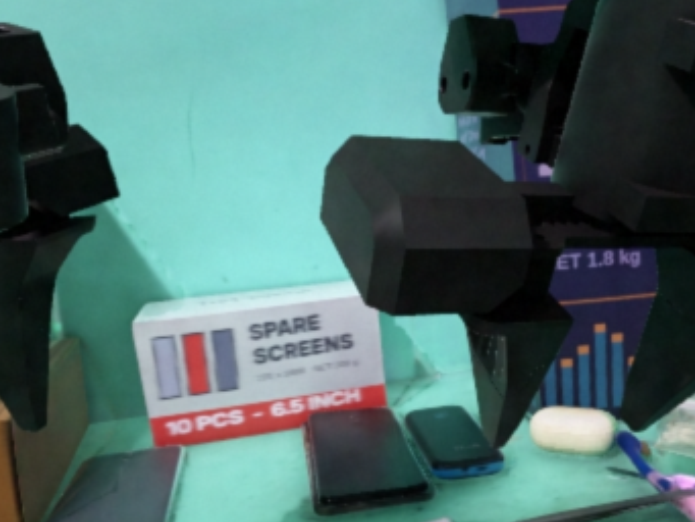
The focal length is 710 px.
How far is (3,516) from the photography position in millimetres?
420

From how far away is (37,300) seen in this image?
0.255 m

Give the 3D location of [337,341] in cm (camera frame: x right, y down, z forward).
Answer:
(-0.6, 6.6, 58.3)

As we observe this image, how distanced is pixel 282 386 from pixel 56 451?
168mm

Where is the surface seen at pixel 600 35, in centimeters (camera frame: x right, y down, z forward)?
(6.8, -6.0, 18.7)

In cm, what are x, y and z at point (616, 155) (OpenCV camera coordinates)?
(7.2, -2.8, 18.5)

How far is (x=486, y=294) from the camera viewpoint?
0.174 meters

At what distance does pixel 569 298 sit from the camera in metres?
0.513

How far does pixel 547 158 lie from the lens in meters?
0.218

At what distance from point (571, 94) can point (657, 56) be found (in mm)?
42

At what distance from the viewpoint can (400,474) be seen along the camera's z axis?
450 mm

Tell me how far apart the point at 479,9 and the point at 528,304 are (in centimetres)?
40.9

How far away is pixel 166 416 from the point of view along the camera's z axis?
56.4cm

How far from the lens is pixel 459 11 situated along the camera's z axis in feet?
1.991

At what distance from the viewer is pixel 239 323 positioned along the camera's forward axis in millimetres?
566
